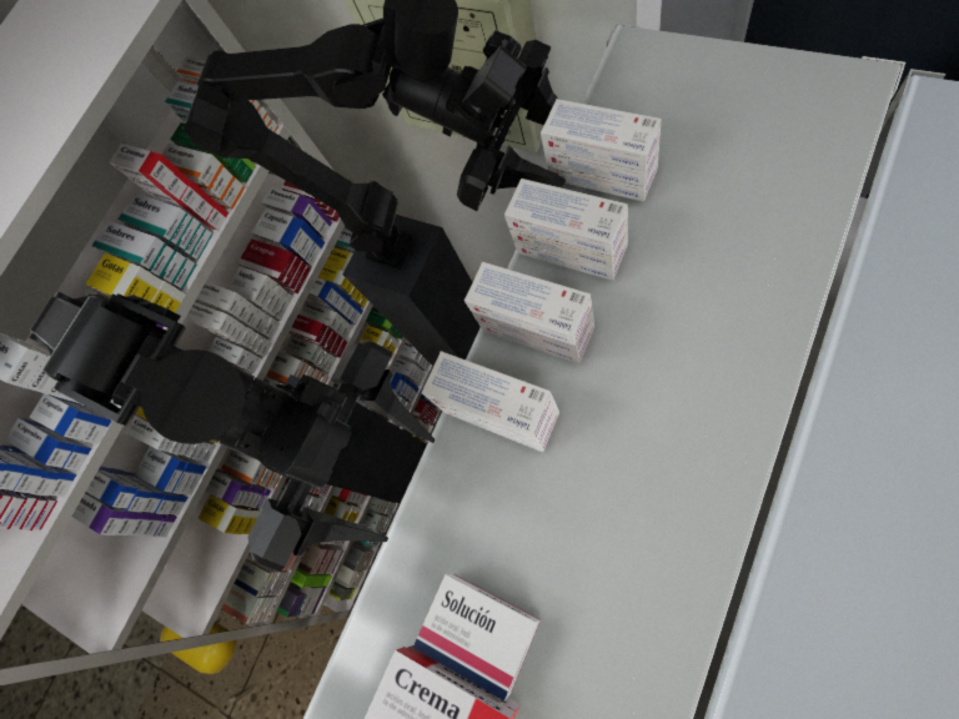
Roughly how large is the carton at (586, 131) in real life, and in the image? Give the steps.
Physical size ≈ 11.0 cm
Edge pixels: (545, 123), (655, 145)
Size in the image = √((655 - 545)² + (145 - 123)²) = 112 px
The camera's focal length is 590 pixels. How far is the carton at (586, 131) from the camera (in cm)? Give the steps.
Depth = focal length × physical size / size in the image = 590 × 11.0 / 112 = 57.9 cm
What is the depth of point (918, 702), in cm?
44.4
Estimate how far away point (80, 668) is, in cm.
123.3
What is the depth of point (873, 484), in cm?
49.6
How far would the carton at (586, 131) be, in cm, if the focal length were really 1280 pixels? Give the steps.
Depth = focal length × physical size / size in the image = 1280 × 11.0 / 112 = 125.7 cm
